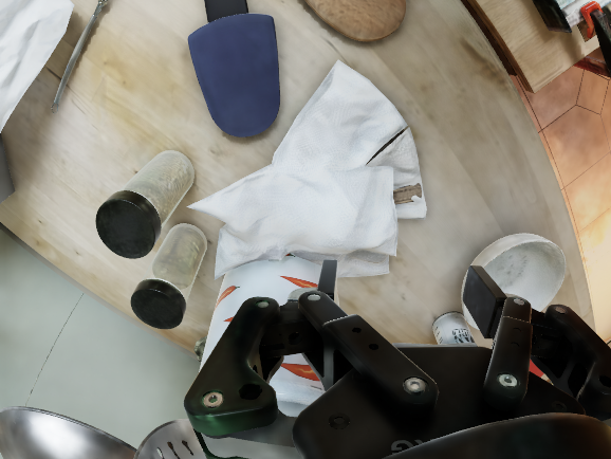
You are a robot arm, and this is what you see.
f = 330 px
fingertip distance (the small clear jar near <166, 191>) (centimeters) = 18.3
the crumpled white sheet near <300, 200> forward separation from the fingertips along the tool axis (centimeters) = 10.8
Wrist image vertical direction from the gripper's centerline for the crumpled white sheet near <300, 200> = up
the spice jar near <185, 254> separation from fingertips (centimeters) = 20.6
the blue spatula near <244, 52> target offset from the gripper tips (centimeters) = 11.0 to the left / 14.2 up / 10.5 forward
